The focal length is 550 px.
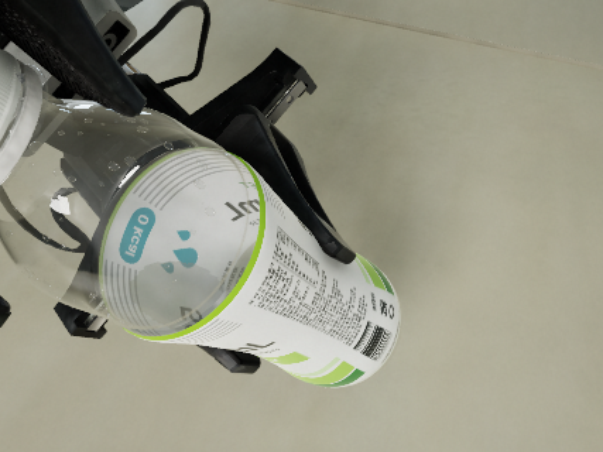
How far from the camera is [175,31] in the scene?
0.726m

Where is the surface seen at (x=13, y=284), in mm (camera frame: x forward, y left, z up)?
(399, 205, -42)

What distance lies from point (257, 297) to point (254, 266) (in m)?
0.013

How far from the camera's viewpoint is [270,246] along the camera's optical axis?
174 millimetres

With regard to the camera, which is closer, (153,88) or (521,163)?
(153,88)

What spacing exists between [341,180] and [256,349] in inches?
12.45

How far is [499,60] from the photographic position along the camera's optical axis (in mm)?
719

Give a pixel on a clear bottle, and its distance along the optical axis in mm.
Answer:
(95,204), 136 mm

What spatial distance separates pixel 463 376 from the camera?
0.358 m

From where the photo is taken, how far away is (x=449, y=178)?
0.518 metres

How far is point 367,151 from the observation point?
545 mm

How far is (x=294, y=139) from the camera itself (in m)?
0.555

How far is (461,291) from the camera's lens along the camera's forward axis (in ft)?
1.354

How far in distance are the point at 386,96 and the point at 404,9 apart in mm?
263

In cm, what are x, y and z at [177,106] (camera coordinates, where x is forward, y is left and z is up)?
(25.7, 5.7, 5.5)

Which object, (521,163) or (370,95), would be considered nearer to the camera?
(521,163)

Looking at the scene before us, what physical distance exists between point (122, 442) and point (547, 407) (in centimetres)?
26.0

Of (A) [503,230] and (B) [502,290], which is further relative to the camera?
(A) [503,230]
